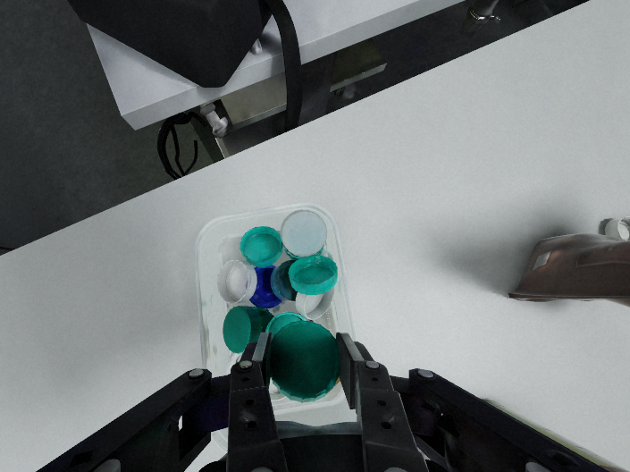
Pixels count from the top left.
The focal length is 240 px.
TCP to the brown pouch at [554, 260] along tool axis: 7 cm
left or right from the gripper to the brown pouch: right
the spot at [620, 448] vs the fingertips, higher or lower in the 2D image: lower
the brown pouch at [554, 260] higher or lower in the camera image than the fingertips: higher
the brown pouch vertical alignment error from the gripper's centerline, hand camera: up: 5 cm
